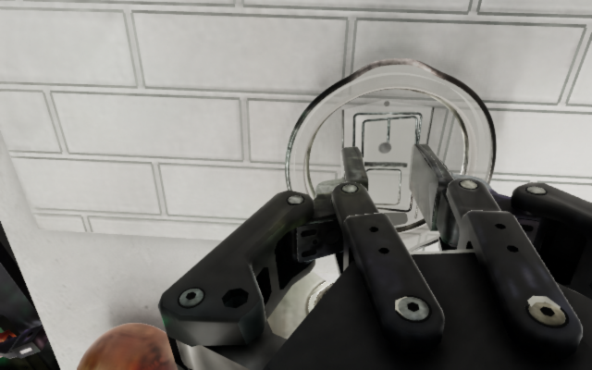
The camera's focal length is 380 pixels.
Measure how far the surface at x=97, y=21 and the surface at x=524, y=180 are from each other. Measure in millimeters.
220mm
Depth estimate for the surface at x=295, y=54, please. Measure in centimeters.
17.2cm
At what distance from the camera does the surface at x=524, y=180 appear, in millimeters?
194mm
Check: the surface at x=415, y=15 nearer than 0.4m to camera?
yes
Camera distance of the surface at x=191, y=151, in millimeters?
199mm
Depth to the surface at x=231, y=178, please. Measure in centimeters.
20.5cm
